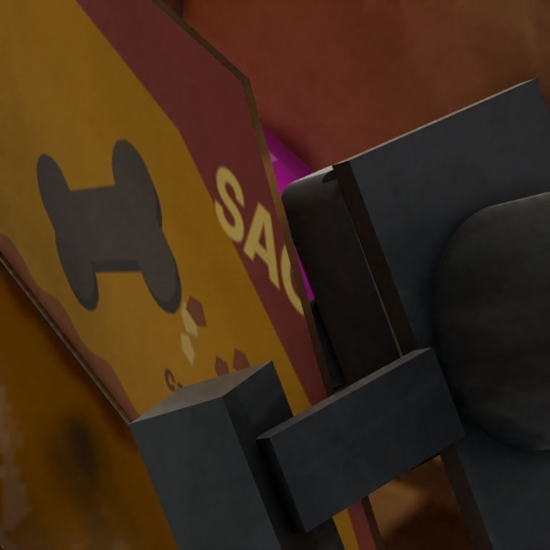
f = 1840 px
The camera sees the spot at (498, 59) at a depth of 478 millimeters.
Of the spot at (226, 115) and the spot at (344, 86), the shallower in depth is the spot at (226, 115).
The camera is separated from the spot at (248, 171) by 391 millimeters.
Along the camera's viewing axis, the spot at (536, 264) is 382 millimeters out.
